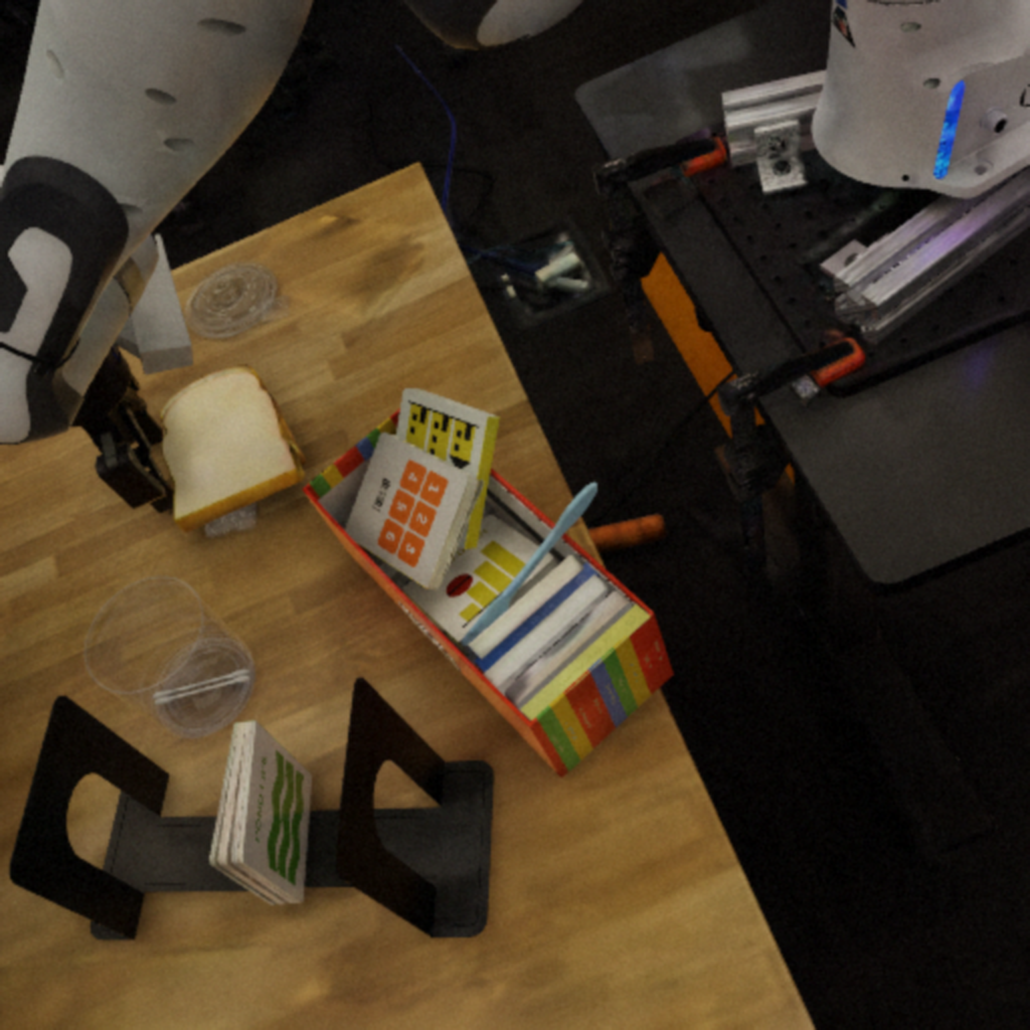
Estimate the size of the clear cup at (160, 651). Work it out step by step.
True size ≈ 12.6 cm
Opposite edges: (108, 599), (231, 722)
Size in pixels = √((231 − 108)² + (722 − 599)²) = 174 px
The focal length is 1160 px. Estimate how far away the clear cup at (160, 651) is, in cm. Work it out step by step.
Depth = focal length × true size ÷ size in pixels = 1160 × 12.6 ÷ 174 = 84.0 cm
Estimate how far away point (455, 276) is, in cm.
105.4
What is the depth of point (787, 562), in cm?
154.5
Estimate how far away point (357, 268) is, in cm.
109.2
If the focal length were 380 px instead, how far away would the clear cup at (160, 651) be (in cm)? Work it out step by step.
Depth = focal length × true size ÷ size in pixels = 380 × 12.6 ÷ 174 = 27.5 cm
